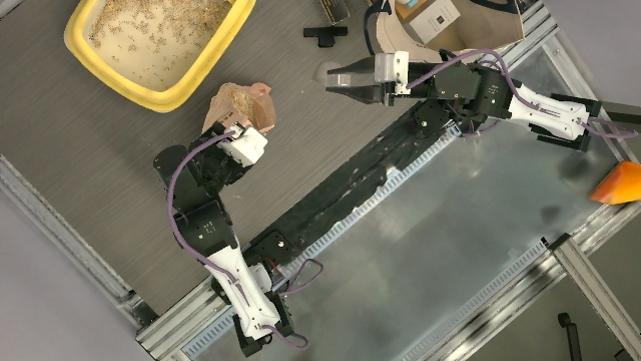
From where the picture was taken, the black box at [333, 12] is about 145 cm away.
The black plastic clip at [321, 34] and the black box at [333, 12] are 6 cm apart.
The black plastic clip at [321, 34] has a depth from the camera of 149 cm.
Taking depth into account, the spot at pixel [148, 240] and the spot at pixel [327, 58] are 58 cm apart.
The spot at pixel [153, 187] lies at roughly 150 cm from the camera.
